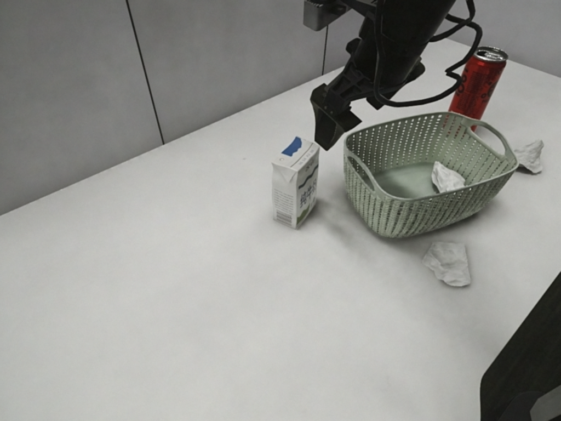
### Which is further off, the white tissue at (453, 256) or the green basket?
the green basket

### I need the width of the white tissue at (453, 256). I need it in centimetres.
approximately 5.8 cm

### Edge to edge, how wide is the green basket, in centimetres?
approximately 23.0 cm

